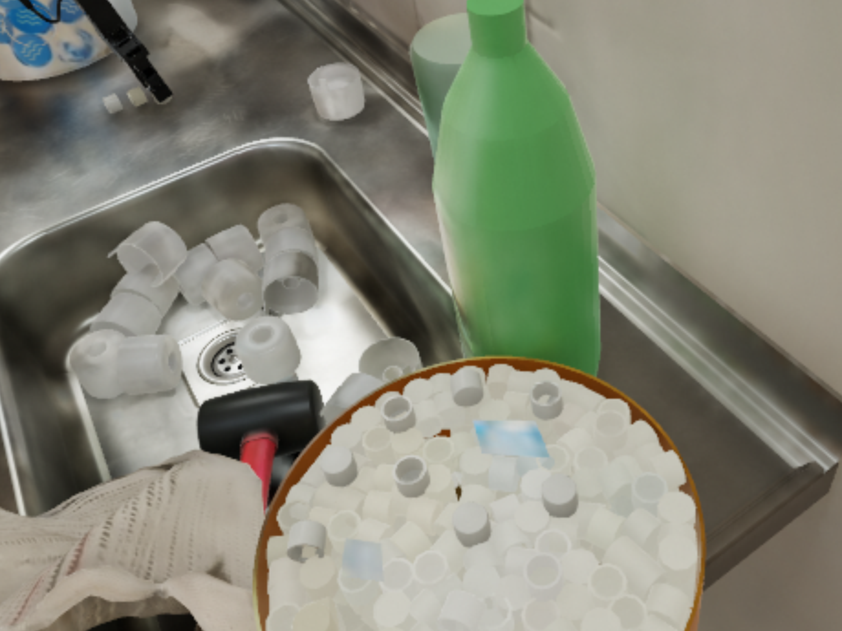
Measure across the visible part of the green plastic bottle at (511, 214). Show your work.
Physical size ≈ 9.0 cm
Edge pixels: (437, 216), (596, 212)
Apparent size = √((596 − 437)² + (216 − 212)²) = 159 px
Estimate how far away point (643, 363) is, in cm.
60.8
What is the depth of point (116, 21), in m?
0.839
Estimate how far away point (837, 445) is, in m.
0.527
